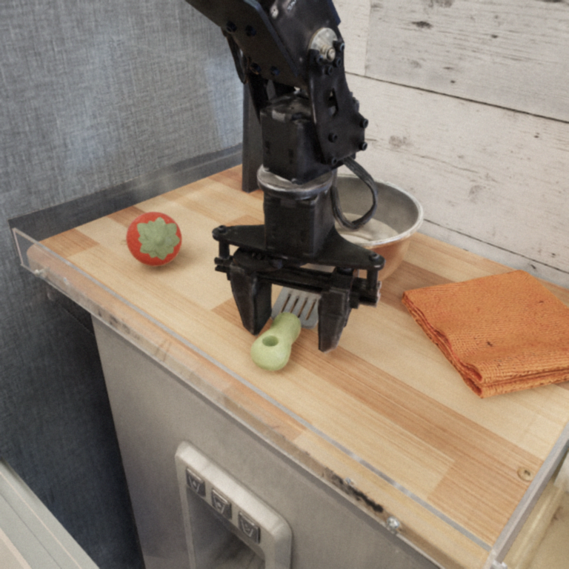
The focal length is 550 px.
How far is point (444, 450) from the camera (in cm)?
28.7
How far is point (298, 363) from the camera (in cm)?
34.0
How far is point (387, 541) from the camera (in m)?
0.303
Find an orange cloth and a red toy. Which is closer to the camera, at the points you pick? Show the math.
Orange cloth: pixel (461, 320), depth ≈ 36.7 cm
Red toy: pixel (164, 235), depth ≈ 41.1 cm
Depths: 36.7 < 41.1
Closer: orange cloth
